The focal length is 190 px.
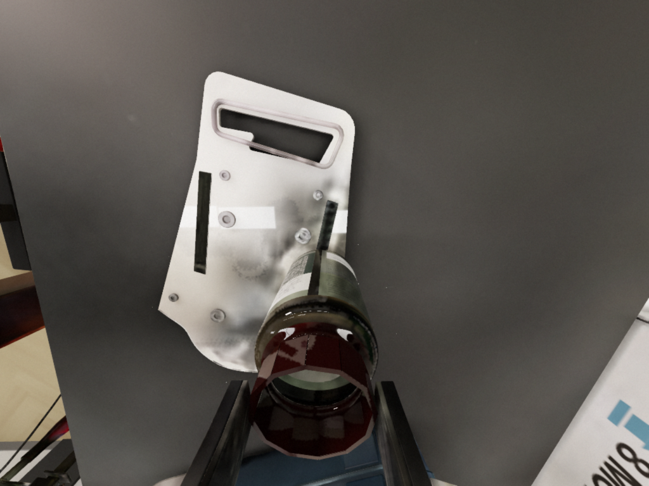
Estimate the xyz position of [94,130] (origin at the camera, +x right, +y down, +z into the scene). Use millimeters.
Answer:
(-211, -103, 174)

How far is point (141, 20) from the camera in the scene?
15.4cm

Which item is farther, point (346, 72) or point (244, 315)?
point (244, 315)

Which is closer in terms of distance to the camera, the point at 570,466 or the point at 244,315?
the point at 244,315

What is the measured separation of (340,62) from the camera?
0.162 m

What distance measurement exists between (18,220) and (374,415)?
5.518 ft

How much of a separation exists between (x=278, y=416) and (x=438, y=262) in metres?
0.198

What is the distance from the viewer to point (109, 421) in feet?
0.851

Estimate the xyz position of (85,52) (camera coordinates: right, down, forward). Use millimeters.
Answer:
(-201, -160, 159)

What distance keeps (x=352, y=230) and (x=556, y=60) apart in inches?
8.89

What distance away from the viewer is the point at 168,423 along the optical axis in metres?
0.261

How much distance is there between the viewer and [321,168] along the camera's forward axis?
16.0cm

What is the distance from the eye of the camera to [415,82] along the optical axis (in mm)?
166

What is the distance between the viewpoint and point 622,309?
0.730 ft

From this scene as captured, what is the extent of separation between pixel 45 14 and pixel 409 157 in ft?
1.066

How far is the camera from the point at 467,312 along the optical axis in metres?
0.222

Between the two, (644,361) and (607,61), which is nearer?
(607,61)
